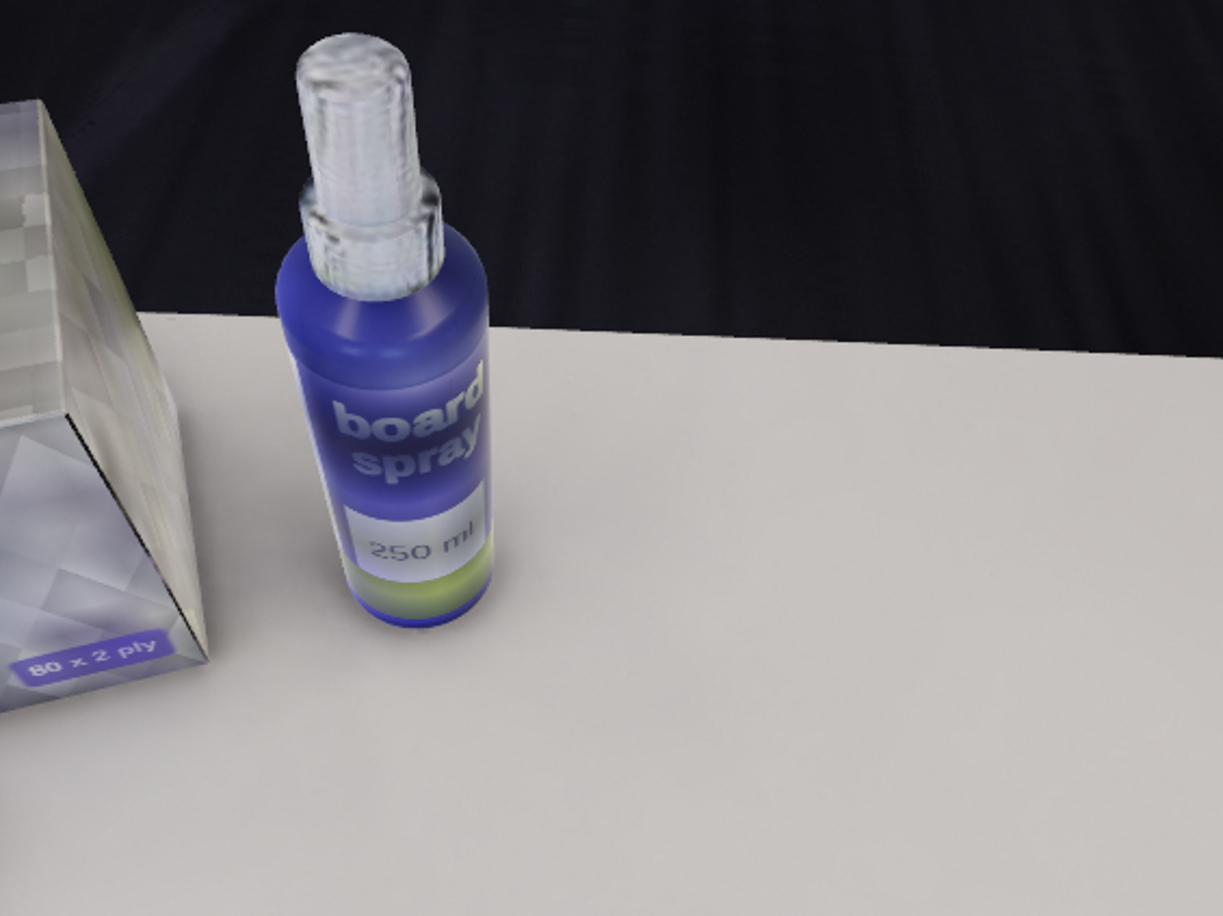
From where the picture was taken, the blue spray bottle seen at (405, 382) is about 24.6 centimeters away.
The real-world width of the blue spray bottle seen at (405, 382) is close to 4.8 centimeters.
